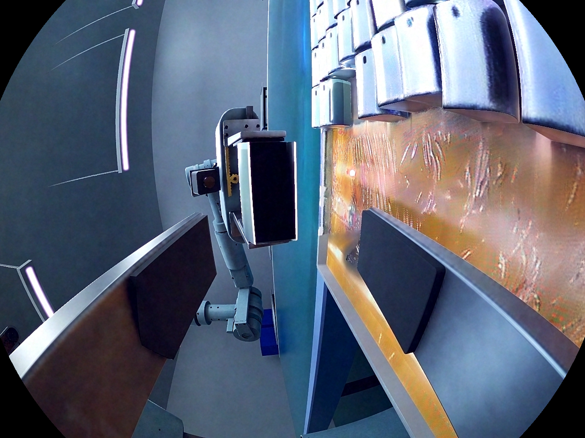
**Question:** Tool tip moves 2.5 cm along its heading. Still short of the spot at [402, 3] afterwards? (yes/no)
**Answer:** Yes

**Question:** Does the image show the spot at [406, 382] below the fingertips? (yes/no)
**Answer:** Yes

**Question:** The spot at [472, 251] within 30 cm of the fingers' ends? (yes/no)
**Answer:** Yes

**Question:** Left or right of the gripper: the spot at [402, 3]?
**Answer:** Right

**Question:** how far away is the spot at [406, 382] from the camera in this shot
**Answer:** 15.5 cm

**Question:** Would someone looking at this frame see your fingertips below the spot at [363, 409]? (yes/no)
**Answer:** No

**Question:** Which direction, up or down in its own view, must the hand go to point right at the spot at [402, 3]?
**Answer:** Up

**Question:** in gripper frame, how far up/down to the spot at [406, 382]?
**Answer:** 16.7 cm down

